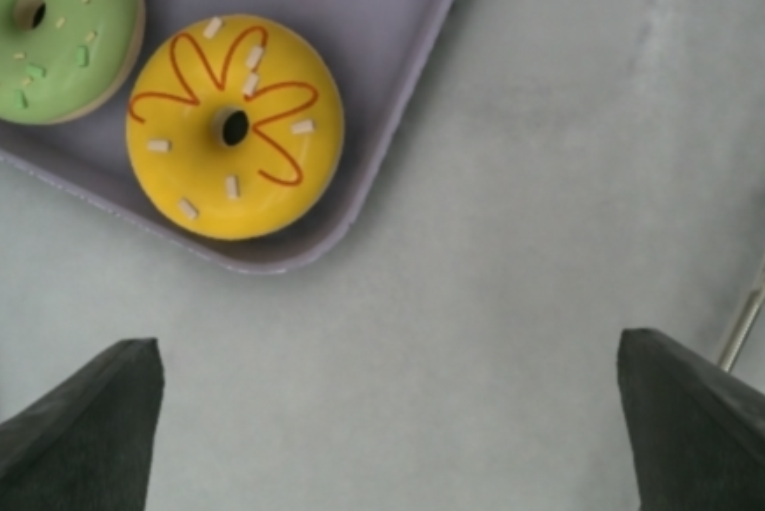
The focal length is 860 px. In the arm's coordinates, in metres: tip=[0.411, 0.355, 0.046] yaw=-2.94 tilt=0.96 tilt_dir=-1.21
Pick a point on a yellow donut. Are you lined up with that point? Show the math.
Yellow donut: pixel (269, 55)
Where the gripper would land if lowered straight down: (477, 308)
Gap right in the picture ≈ -0.055 m
Gap up in the picture ≈ 0.075 m
Picture right, in the arm's axes = (cos(yaw), sin(yaw)) = (cos(-2.94), sin(-2.94)) = (-0.980, -0.200)
Picture up, in the arm's axes = (-sin(yaw), cos(yaw)) = (0.200, -0.980)
Move = gap right · picture right + gap up · picture up = -0.055 · (-0.980, -0.200) + 0.075 · (0.200, -0.980) = (0.069, -0.062) m
Target = tip + move = (0.411, 0.355) + (0.069, -0.062) = (0.480, 0.293) m
Length of the move = √(0.069² + (-0.062)²) = 0.093 m
Lined up (within 0.02 m)? 0.093 ≥ 0.02, so no
